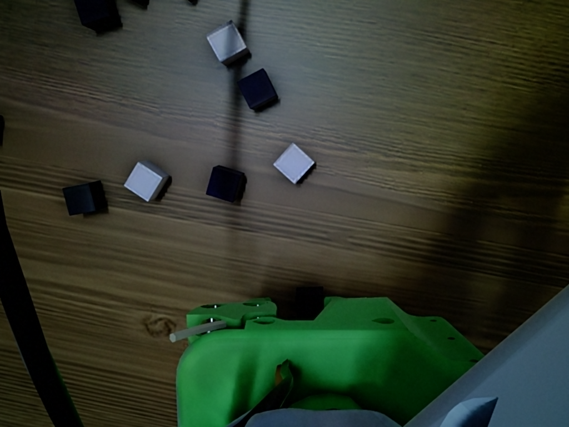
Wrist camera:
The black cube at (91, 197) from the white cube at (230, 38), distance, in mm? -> 79 mm
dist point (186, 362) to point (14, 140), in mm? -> 146 mm
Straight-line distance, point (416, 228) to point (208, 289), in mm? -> 87 mm
